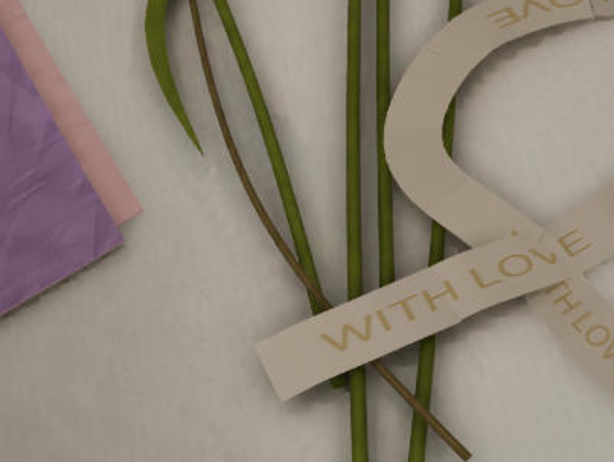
point (575, 258) distance from lens: 40.1 cm.
camera depth of point (189, 197): 44.1 cm.
point (300, 356) camera depth: 38.1 cm.
point (15, 357) distance from lens: 41.9 cm.
point (456, 252) depth value: 41.2 cm.
